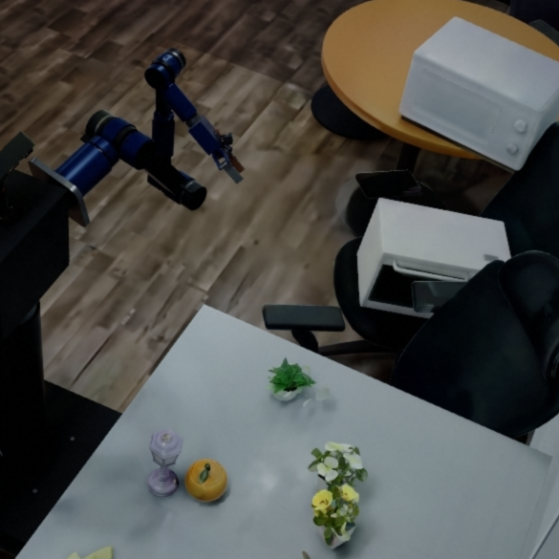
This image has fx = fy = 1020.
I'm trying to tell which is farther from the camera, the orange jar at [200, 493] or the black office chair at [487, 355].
The black office chair.

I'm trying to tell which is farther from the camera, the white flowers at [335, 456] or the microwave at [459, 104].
The microwave.

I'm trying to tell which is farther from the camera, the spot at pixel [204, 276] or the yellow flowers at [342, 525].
The spot at pixel [204, 276].

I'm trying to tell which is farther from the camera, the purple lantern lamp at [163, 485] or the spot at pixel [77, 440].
The spot at pixel [77, 440].

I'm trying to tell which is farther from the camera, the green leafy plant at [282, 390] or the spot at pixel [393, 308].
The spot at pixel [393, 308].

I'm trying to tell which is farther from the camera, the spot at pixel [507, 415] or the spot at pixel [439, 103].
The spot at pixel [439, 103].

